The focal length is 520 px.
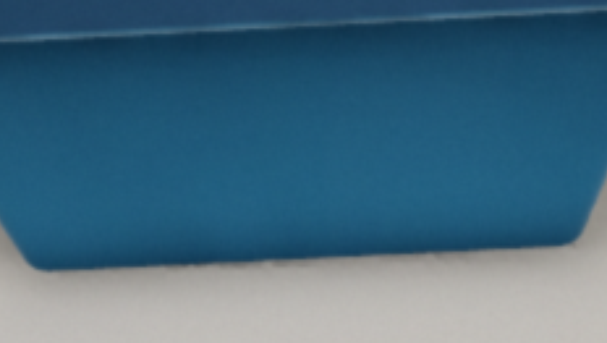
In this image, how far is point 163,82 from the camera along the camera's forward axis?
0.065 metres

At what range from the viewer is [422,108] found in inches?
2.63

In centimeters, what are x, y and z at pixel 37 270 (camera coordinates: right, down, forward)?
(-4.3, 1.5, 9.0)

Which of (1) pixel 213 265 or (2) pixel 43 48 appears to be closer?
(2) pixel 43 48

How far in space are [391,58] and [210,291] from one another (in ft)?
0.148

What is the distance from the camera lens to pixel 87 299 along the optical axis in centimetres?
8.4

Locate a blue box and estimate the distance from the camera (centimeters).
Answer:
(255, 40), 6.1 centimeters

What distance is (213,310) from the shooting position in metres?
0.080

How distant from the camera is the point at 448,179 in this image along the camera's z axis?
7.4cm

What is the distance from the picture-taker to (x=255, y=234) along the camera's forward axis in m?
0.082

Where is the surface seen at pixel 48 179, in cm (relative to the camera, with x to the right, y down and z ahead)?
(-3.6, 0.0, 7.6)

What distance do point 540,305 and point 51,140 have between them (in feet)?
0.233

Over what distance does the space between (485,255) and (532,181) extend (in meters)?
0.015

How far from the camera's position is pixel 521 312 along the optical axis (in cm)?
7.4

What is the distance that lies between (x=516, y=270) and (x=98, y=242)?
0.064m

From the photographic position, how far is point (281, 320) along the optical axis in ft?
0.253
